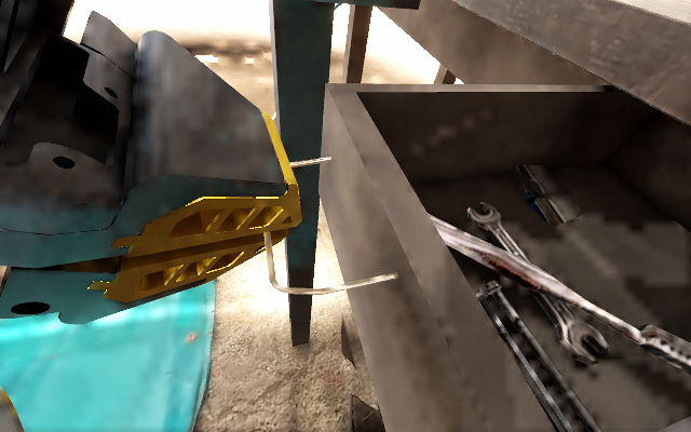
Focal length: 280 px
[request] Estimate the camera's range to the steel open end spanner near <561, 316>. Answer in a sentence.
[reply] Seen from the camera, the steel open end spanner near <561, 316> lies at a depth of 14.6 cm.
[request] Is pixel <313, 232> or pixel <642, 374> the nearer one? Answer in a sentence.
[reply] Out of pixel <313, 232> and pixel <642, 374>, closest to the camera is pixel <642, 374>.
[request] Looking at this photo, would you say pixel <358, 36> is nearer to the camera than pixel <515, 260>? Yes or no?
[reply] no
